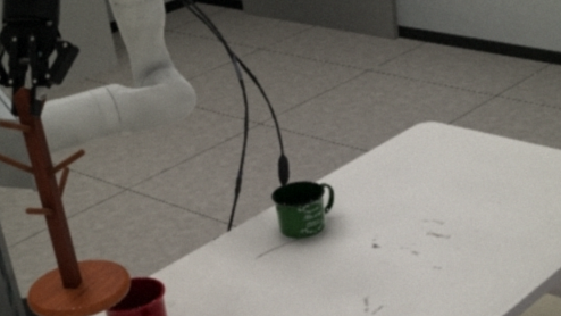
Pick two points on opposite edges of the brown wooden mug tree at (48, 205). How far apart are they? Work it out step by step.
True span ≈ 28.9 cm
Opposite edges: (18, 123), (88, 315)
Span in the image = √((88 - 18)² + (315 - 123)²) = 204 px
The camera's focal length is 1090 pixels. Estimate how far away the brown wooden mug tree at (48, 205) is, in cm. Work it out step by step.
Depth = focal length · true span / span in the image = 1090 · 28.9 / 204 = 154.4 cm
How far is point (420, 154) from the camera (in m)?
2.28
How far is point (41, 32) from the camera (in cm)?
145.9
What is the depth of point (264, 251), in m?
1.95
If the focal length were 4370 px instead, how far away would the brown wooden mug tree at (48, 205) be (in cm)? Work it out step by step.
Depth = focal length · true span / span in the image = 4370 · 28.9 / 204 = 619.1 cm
